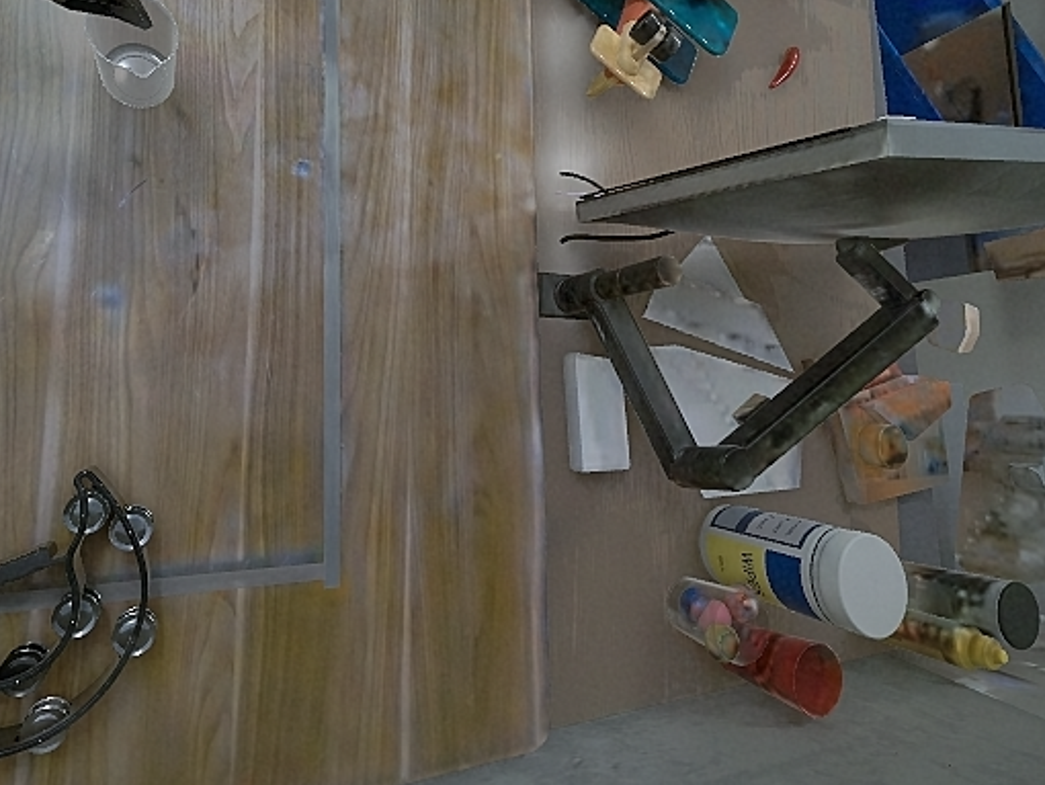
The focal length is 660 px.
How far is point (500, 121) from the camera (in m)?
0.83
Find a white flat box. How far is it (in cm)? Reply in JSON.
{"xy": [601, 427], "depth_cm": 83.7}
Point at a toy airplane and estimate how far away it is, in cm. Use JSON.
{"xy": [689, 3], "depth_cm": 91.8}
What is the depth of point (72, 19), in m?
0.66
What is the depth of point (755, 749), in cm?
74.8
